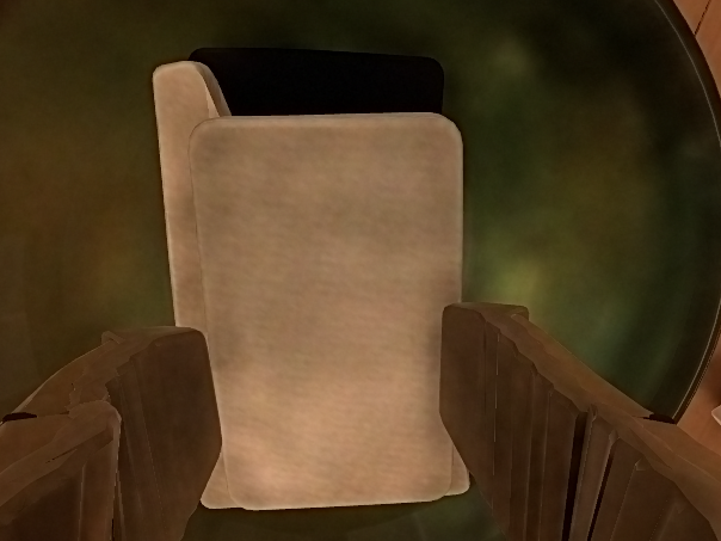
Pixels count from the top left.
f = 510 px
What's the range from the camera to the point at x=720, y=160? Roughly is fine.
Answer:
That's 5 in.
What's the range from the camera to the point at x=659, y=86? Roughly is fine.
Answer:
That's 5 in.
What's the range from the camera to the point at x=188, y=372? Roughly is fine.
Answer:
That's 3 in.
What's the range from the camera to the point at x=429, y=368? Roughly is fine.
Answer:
That's 5 in.
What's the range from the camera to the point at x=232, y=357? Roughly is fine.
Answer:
That's 5 in.
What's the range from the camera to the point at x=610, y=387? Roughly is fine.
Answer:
That's 3 in.
